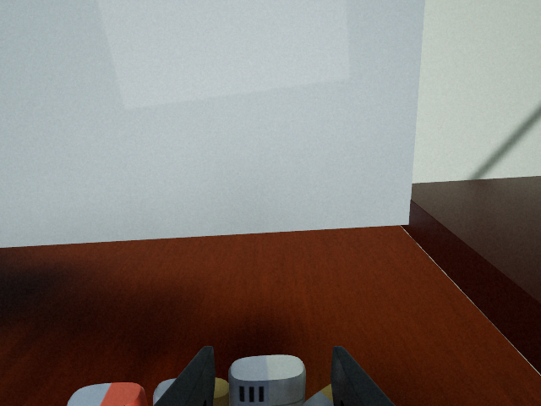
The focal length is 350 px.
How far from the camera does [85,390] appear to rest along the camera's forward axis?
0.389 ft

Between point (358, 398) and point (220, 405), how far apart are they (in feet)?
0.17

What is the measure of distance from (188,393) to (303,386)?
45 millimetres

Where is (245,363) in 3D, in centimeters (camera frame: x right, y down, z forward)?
(-0.8, 5.2, 11.4)

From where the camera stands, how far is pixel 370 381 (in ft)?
0.29

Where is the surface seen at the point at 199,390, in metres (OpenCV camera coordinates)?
(-0.018, 0.048, 0.089)

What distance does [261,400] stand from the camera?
0.358 ft

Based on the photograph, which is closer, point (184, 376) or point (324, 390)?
point (184, 376)

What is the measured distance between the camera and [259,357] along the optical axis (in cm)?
11.6

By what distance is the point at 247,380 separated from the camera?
10.7 cm

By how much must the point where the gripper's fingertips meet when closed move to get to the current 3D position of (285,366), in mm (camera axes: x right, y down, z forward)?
(4, 2, 0)

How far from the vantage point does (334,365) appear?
0.11 m

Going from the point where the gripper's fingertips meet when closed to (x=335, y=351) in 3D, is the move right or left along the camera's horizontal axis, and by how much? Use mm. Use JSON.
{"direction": "right", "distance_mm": 19}

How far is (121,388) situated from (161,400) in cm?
5.0

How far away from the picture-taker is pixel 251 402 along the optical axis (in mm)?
109

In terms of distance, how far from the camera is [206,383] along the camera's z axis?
9.8 cm

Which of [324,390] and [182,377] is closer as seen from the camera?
[182,377]

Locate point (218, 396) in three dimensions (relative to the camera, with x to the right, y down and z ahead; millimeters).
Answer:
(-17, 62, 112)

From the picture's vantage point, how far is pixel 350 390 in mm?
87

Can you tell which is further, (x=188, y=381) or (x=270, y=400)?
(x=270, y=400)

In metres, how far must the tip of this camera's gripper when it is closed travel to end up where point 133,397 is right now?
0.05

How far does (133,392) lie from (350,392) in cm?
7.3
